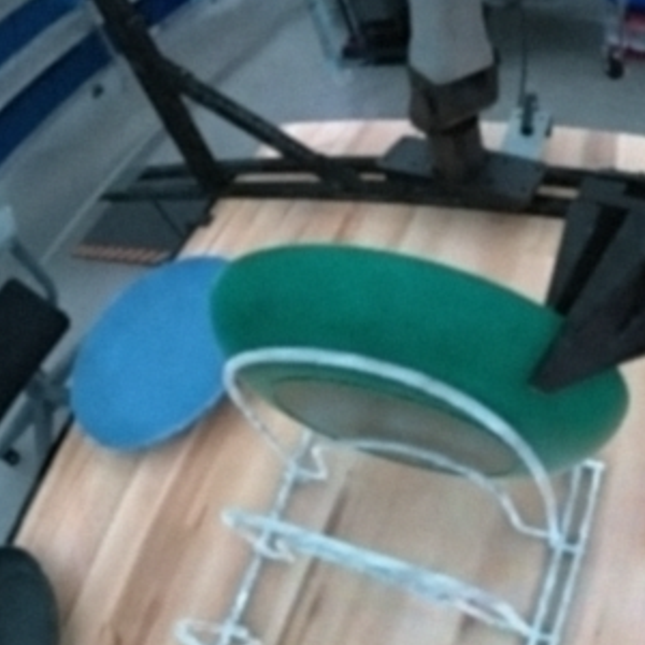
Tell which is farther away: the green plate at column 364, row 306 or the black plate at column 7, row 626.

The black plate.

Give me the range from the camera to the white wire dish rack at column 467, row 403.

About 20.1 centimeters.

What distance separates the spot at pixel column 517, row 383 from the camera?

About 19.7 centimeters.

